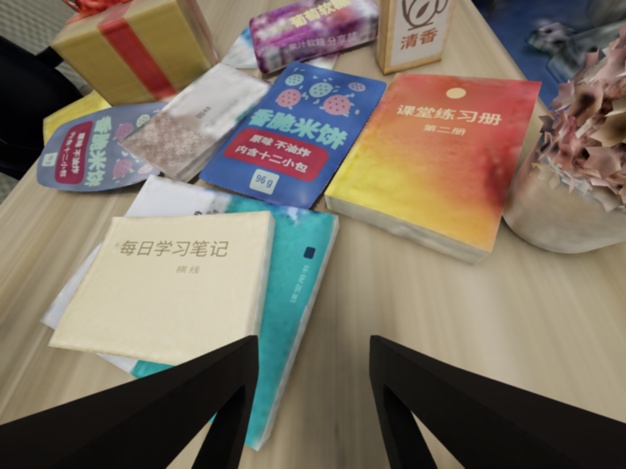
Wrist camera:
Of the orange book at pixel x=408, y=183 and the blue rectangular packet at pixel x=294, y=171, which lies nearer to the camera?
The orange book is closer to the camera.
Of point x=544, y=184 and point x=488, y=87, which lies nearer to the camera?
Point x=544, y=184 is closer to the camera.
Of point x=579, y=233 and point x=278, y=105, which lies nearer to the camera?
Point x=579, y=233 is closer to the camera.
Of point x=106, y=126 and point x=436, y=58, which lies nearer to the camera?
Point x=436, y=58 is closer to the camera.
